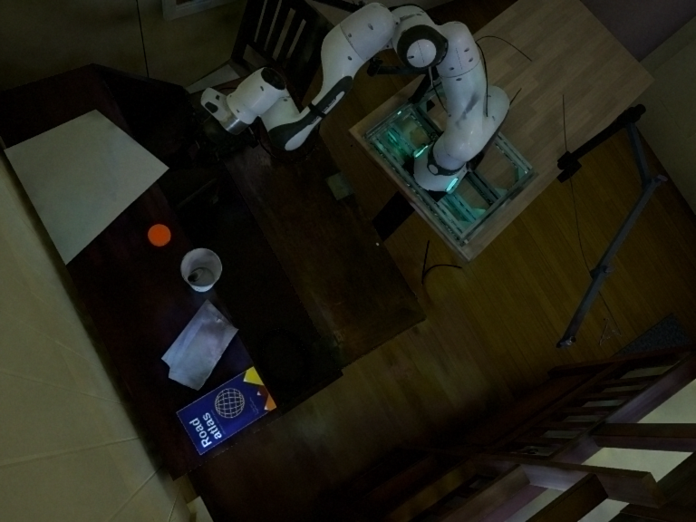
**Camera-to-chair at (311,53) range in meters?**
2.00

**I want the one farther from the camera, the surface at (351,159) or the book at (213,408).**
surface at (351,159)

**Along the viewing direction, how far away is the white paper sheet at (94,151) in meters?**
1.36

**From this vantage point, how far off is the folded paper napkin at (209,338) in meters?**
1.30

**depth of the surface at (340,47)
Answer in meters.**
1.34

